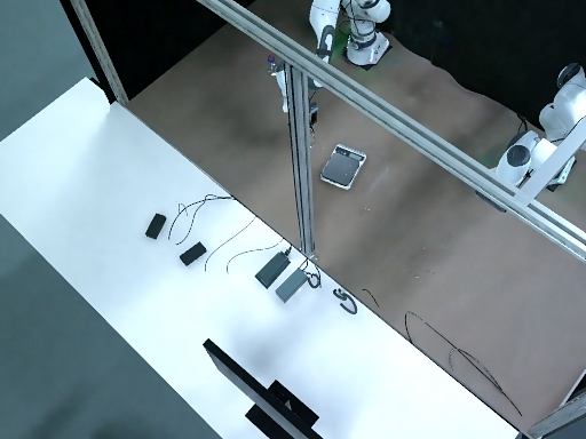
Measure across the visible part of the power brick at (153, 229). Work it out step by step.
Physical span ≈ 11.2 cm
Opposite edges: (150, 237), (161, 215)
Span in the image = √((161 - 150)² + (237 - 215)²) = 25 px
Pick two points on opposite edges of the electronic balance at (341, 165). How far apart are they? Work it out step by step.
Physical span ≈ 14.6 cm
Opposite edges: (328, 158), (356, 173)
Span in the image = √((356 - 328)² + (173 - 158)²) = 32 px
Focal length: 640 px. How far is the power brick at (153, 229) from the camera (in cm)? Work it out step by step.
Distance = focal length · physical span / span in the image = 640 · 11.2 / 25 = 286.7 cm
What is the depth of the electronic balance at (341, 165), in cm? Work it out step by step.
Distance = focal length · physical span / span in the image = 640 · 14.6 / 32 = 292.0 cm
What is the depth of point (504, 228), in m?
2.719
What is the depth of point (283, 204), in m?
2.825
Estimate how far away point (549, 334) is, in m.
2.500
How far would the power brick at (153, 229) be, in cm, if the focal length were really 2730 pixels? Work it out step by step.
Distance = focal length · physical span / span in the image = 2730 · 11.2 / 25 = 1223.0 cm
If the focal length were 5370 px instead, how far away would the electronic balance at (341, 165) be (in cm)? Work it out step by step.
Distance = focal length · physical span / span in the image = 5370 · 14.6 / 32 = 2450.1 cm
